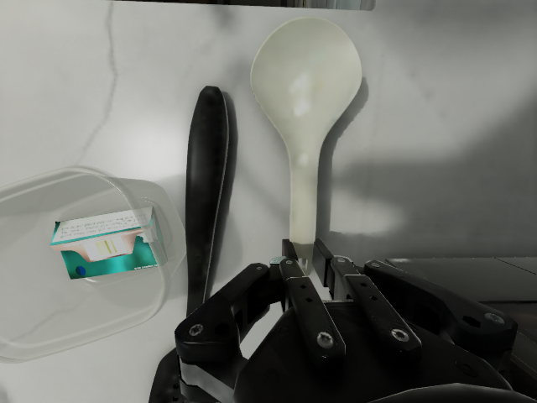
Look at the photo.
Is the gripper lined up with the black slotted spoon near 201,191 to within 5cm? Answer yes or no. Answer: no
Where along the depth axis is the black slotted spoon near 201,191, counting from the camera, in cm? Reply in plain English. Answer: The estimated depth of the black slotted spoon near 201,191 from the camera is 16.9cm.
